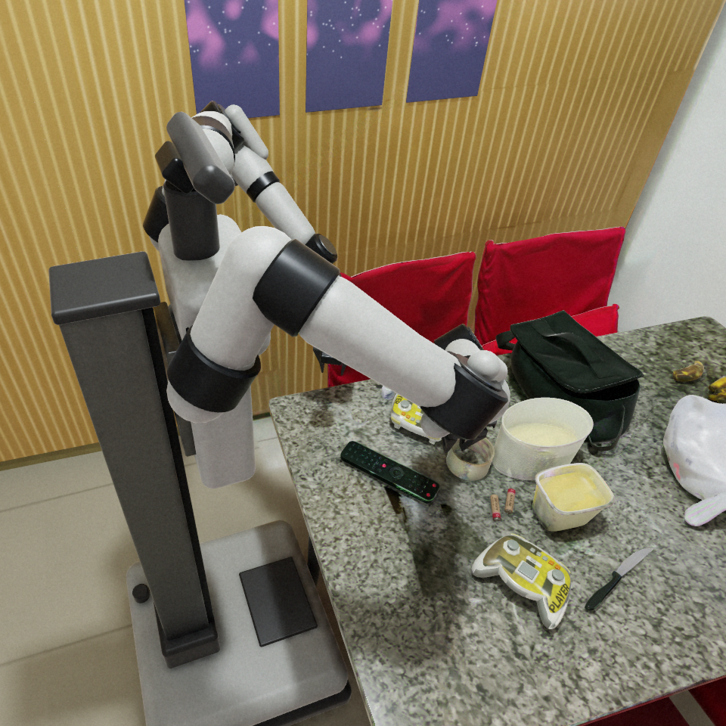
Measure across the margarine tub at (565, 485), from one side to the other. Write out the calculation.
Physical span ≈ 11.0 cm
Edge pixels: (565, 465), (578, 526)
Apparent span = √((578 - 565)² + (526 - 465)²) = 62 px
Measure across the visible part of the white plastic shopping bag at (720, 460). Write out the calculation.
Physical span ≈ 21.0 cm
Edge pixels: (720, 403), (720, 512)
Apparent span = 512 - 403 = 109 px
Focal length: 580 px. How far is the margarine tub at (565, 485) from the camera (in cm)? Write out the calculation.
Depth = focal length · physical span / apparent span = 580 · 11.0 / 62 = 102.9 cm
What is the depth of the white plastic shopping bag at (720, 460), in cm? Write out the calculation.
Depth = focal length · physical span / apparent span = 580 · 21.0 / 109 = 111.7 cm
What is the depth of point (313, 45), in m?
1.354
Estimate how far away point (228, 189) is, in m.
0.614
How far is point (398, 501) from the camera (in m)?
1.085
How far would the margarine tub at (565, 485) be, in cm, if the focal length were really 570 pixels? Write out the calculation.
Depth = focal length · physical span / apparent span = 570 · 11.0 / 62 = 101.1 cm
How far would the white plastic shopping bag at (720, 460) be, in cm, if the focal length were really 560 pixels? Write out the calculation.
Depth = focal length · physical span / apparent span = 560 · 21.0 / 109 = 107.9 cm
